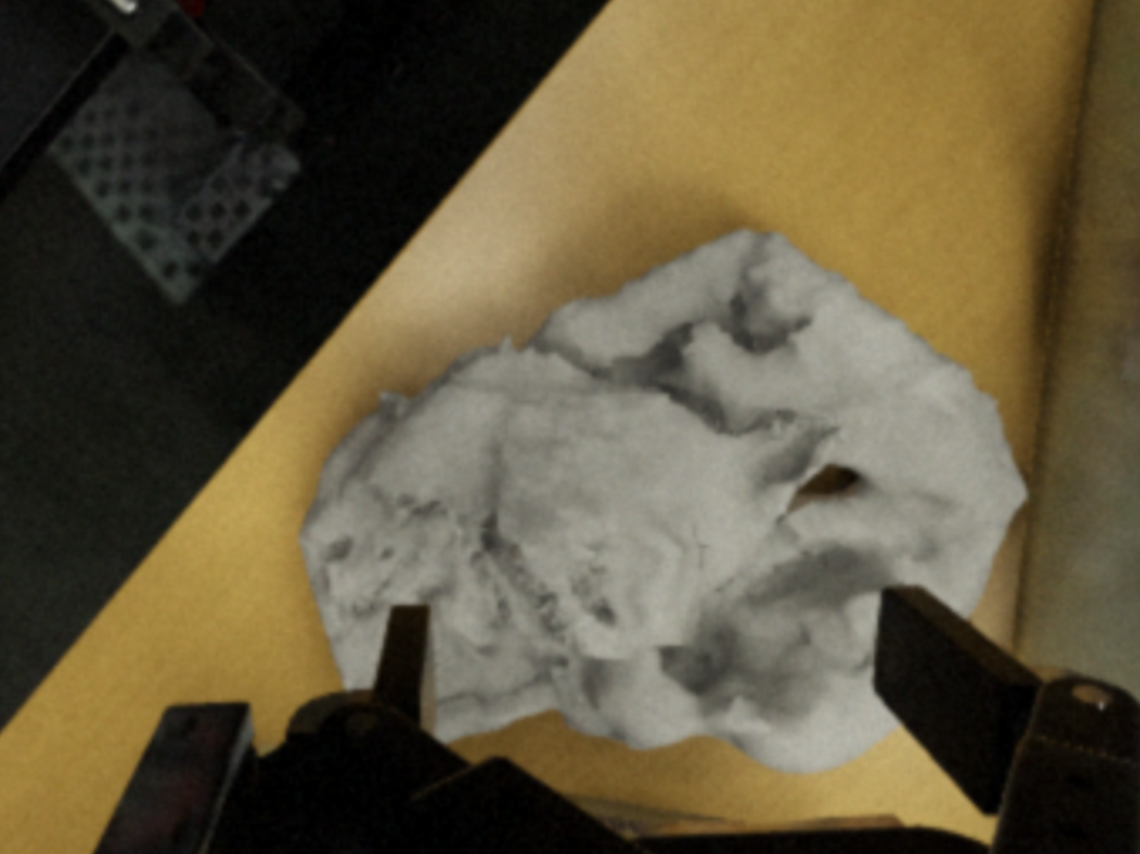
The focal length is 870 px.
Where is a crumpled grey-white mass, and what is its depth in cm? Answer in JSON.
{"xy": [539, 553], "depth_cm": 24.2}
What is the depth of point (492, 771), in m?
0.094
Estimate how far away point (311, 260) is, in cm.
101.6
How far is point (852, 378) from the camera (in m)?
0.250
